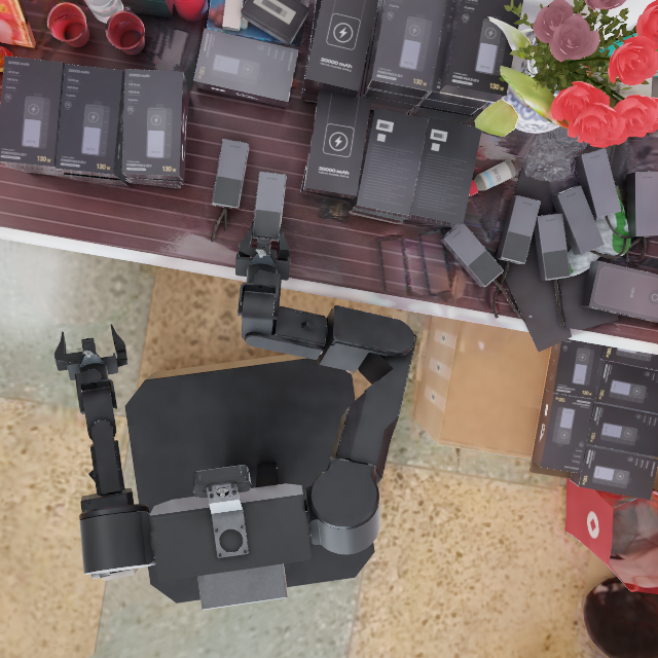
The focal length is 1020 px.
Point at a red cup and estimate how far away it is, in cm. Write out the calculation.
Location: (118, 24)
Endpoints: (125, 10), (125, 53)
Span in the image = 53 - 10 = 43 px
Real span ≈ 8.0 cm
Depth = focal length · real span / span in the image = 1020 · 8.0 / 43 = 189.8 cm
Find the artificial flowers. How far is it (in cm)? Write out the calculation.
Location: (597, 122)
Endpoints: (500, 74), (654, 74)
Span in the image = 654 - 500 = 154 px
Real span ≈ 23.1 cm
Depth = focal length · real span / span in the image = 1020 · 23.1 / 154 = 153.0 cm
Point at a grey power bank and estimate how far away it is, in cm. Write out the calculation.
Location: (265, 215)
Endpoints: (254, 204), (282, 208)
Span in the image = √((282 - 254)² + (208 - 204)²) = 28 px
Real span ≈ 5.3 cm
Depth = focal length · real span / span in the image = 1020 · 5.3 / 28 = 193.1 cm
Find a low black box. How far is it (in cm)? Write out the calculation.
Location: (270, 69)
Endpoints: (198, 57), (292, 78)
Span in the image = √((292 - 198)² + (78 - 57)²) = 96 px
Real span ≈ 18.3 cm
Depth = focal length · real span / span in the image = 1020 · 18.3 / 96 = 194.4 cm
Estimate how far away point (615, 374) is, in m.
2.484
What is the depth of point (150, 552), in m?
1.733
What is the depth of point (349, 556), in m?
2.749
